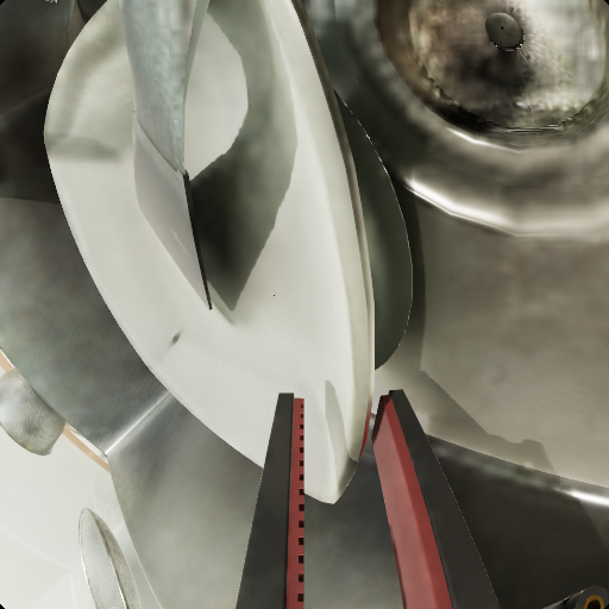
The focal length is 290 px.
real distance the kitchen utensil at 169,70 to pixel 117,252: 6.9 in
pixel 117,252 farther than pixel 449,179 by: 4.0 in
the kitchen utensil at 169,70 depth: 1.3 in
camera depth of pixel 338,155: 1.4 in
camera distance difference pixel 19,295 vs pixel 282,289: 3.8 in
